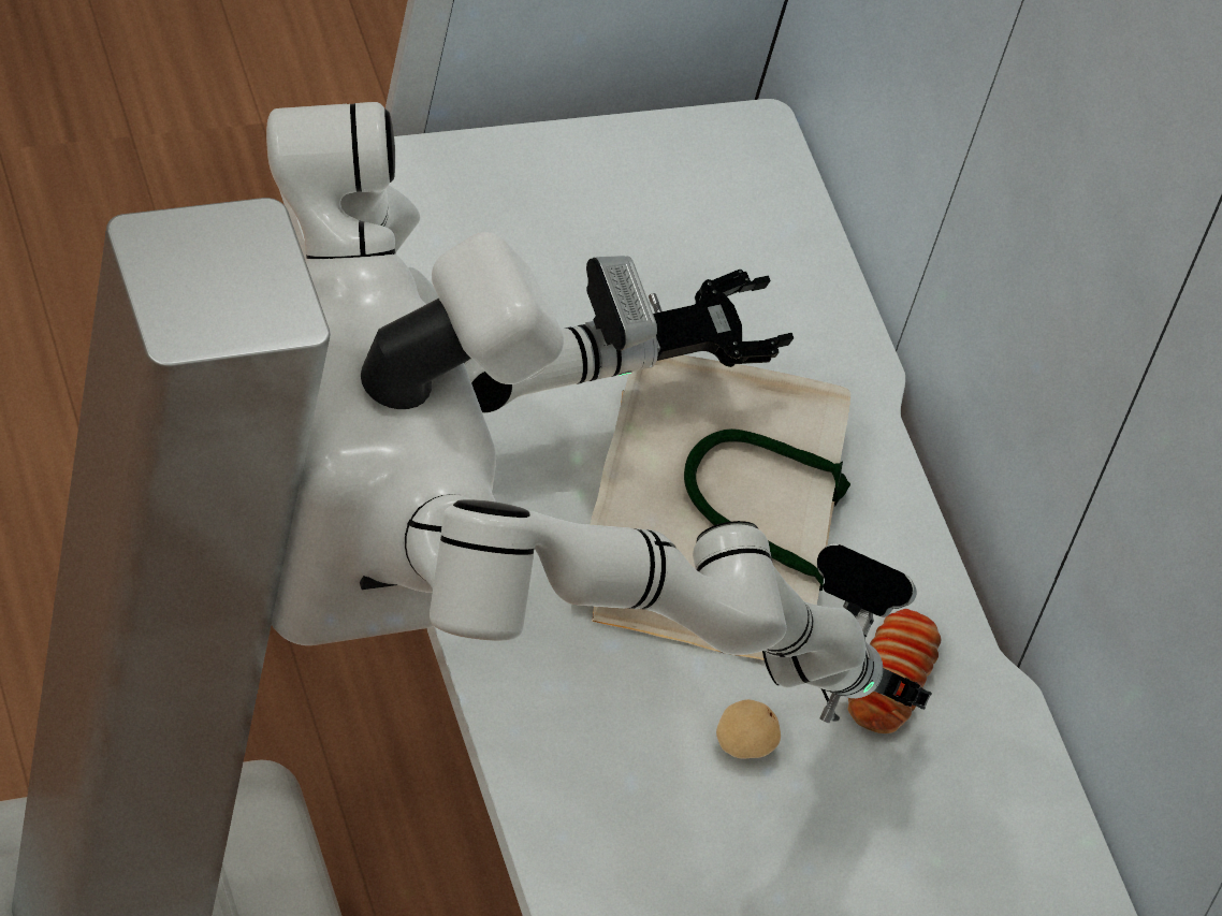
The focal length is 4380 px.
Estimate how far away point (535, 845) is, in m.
4.222
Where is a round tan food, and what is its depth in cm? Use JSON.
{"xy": [757, 730], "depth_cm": 429.8}
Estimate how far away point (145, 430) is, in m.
3.702
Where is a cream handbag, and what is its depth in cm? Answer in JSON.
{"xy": [768, 445], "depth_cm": 450.2}
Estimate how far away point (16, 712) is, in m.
5.094
